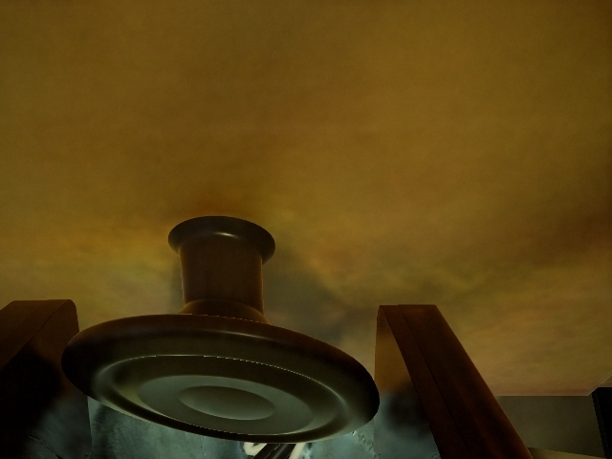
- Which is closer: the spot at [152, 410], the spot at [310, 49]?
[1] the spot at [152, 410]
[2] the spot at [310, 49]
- 2
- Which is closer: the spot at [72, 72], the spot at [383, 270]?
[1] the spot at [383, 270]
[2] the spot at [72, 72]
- 2
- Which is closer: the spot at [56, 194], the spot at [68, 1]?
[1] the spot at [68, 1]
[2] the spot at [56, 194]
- 1
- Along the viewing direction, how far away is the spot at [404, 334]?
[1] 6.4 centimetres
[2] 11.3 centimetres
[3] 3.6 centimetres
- 1
